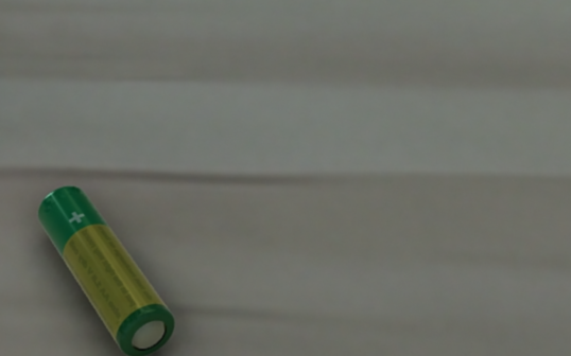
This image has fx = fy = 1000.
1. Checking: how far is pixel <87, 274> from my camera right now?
22.6 centimeters.
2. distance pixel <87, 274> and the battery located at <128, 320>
1.8 centimeters.
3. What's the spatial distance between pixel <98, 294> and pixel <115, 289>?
0.5 centimeters.
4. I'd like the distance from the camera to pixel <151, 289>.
22.2 centimeters.
